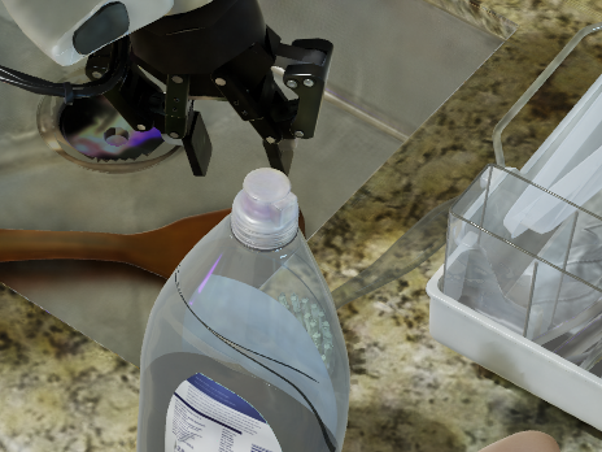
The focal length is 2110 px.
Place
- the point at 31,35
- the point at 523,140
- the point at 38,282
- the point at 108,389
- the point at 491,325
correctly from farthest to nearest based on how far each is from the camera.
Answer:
the point at 38,282, the point at 523,140, the point at 108,389, the point at 491,325, the point at 31,35

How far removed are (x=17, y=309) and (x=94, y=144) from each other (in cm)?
36.0

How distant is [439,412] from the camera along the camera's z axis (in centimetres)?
122.5

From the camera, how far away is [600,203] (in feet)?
4.25

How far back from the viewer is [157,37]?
109.1 centimetres

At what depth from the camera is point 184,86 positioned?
1.15 metres

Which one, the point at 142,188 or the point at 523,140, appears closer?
the point at 523,140

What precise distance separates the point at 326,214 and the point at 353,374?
12.26 inches

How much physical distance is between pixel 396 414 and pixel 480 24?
0.36 metres

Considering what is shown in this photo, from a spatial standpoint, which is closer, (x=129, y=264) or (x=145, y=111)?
(x=145, y=111)

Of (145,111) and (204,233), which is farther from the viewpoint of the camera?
(204,233)

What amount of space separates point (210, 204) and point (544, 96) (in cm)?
27.4

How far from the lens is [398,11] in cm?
151.4

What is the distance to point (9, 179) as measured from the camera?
1.54 meters

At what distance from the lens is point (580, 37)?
1.32m

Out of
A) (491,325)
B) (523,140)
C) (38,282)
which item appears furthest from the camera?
(38,282)

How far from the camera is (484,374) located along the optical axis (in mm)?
1246

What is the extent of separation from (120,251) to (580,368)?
17.92 inches

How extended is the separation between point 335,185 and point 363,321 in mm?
303

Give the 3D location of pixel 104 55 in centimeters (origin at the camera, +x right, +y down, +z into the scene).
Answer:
(-10.9, -9.4, 116.7)

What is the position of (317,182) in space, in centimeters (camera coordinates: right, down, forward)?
(1.2, -3.2, 155.8)

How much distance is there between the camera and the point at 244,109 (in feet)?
3.80

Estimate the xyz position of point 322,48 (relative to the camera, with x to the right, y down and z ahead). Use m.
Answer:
(0.012, -0.096, 1.140)
